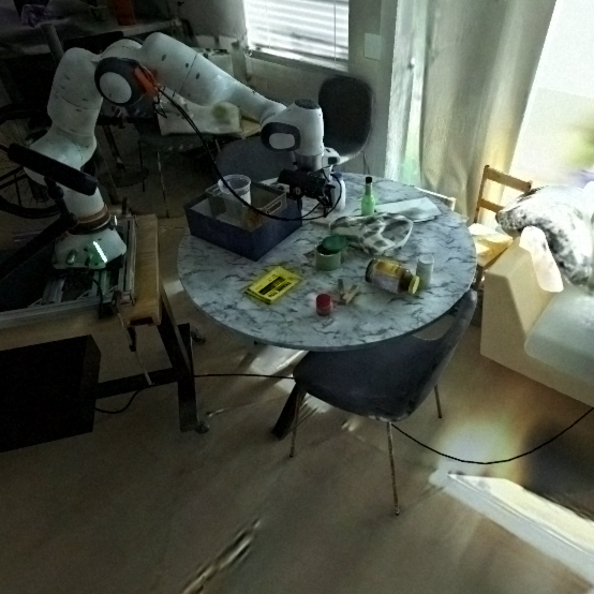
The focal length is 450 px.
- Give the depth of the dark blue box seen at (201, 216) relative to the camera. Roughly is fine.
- 1.6 m.
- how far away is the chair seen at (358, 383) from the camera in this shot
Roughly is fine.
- 1.5 m.
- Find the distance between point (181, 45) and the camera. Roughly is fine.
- 1.2 m.
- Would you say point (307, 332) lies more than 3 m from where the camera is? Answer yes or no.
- No.
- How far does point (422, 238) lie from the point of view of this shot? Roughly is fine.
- 1.6 m.
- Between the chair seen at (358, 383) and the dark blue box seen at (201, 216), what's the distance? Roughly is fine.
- 0.8 m.
